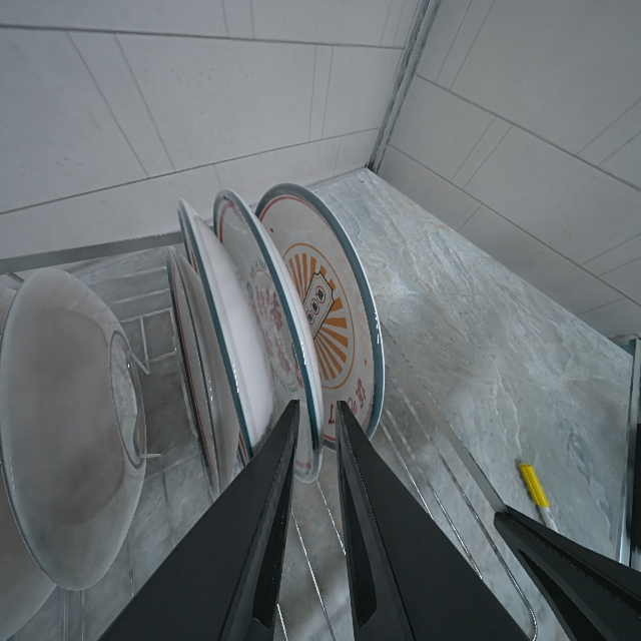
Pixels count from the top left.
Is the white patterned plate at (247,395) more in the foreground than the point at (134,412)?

yes

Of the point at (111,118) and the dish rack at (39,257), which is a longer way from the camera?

point at (111,118)

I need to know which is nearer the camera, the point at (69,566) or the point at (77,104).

point at (69,566)

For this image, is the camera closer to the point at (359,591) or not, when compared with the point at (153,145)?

yes

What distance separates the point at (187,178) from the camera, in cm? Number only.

30.6

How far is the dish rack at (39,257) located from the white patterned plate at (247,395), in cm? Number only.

23.9

